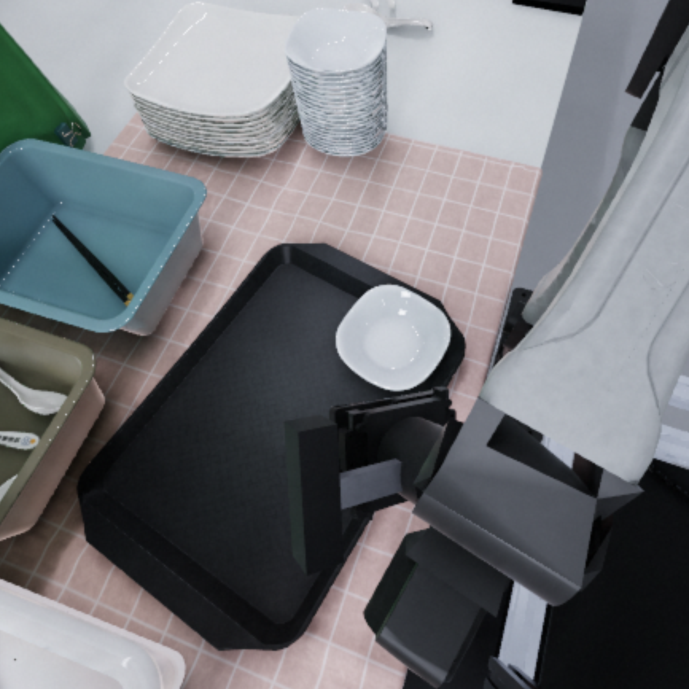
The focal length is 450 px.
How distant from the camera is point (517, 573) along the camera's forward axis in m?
0.175

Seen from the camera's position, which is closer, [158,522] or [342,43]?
[158,522]

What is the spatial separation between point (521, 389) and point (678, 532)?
1.596 feet

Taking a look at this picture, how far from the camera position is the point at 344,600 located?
0.457 meters

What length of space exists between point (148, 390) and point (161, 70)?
49.8 cm

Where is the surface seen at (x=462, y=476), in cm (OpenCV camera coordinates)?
(4.8, 5.4, 18.1)

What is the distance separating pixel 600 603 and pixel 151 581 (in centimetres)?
46.6

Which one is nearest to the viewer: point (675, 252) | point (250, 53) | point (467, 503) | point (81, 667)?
point (675, 252)

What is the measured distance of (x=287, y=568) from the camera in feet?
1.539

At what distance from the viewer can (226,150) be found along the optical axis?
2.263ft

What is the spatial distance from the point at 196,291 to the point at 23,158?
0.302m

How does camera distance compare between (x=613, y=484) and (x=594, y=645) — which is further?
(x=594, y=645)

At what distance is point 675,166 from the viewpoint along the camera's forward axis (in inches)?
6.10

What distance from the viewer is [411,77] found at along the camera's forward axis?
30.79 inches

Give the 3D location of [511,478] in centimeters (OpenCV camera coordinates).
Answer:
(6.6, 5.2, 17.4)

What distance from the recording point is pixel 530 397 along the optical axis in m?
0.168

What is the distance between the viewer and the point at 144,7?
0.922 meters

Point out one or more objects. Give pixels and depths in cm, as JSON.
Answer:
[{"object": "blue bin", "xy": [156, 209], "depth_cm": 64.3}, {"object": "white spoon", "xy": [40, 403], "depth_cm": 56.3}]
